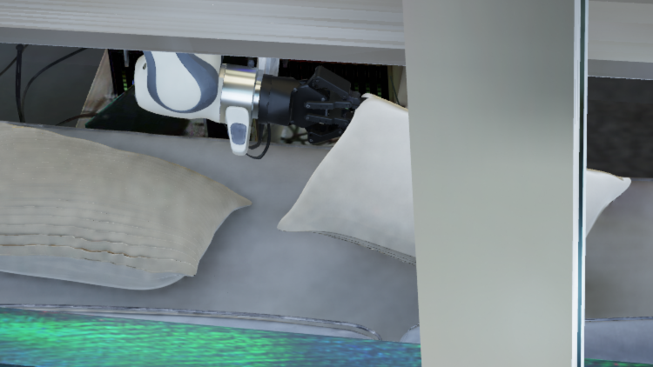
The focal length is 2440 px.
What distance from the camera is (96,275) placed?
3.522 meters

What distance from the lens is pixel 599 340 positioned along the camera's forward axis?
285.9 cm

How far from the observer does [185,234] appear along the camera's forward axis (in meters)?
3.485

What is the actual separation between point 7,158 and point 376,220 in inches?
23.58

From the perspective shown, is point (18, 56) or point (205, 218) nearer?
point (205, 218)

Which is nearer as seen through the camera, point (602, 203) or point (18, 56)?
point (602, 203)

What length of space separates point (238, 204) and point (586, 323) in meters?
0.897

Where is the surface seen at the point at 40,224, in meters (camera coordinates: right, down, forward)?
(-0.414, 0.060, 3.525)

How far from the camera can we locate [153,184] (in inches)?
139.80

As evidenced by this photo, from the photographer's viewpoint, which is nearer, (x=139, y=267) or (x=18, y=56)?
(x=139, y=267)

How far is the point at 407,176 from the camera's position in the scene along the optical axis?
11.181ft

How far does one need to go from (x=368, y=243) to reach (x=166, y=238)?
0.294 m

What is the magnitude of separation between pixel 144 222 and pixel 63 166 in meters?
0.170

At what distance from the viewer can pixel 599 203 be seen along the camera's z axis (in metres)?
3.394

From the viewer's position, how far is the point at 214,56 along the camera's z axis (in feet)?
11.381

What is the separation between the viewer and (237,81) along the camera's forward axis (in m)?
3.549

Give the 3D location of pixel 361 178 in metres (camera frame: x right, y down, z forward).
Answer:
(0.049, -0.007, 3.410)
